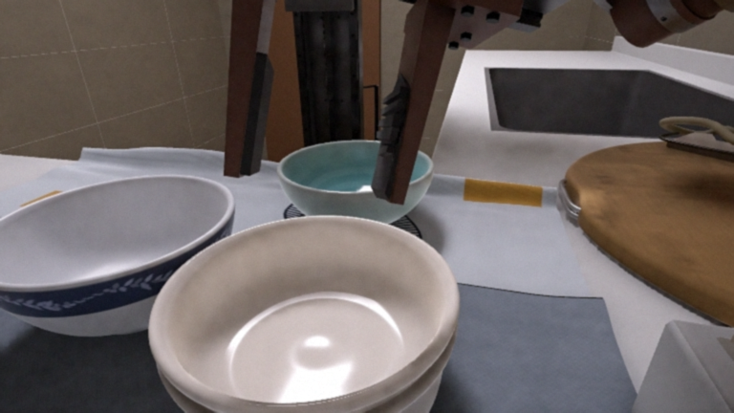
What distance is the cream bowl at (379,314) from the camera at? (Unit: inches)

7.8 in.

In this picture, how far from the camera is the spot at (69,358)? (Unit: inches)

7.7 in.

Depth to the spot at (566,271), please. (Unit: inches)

10.1 in.

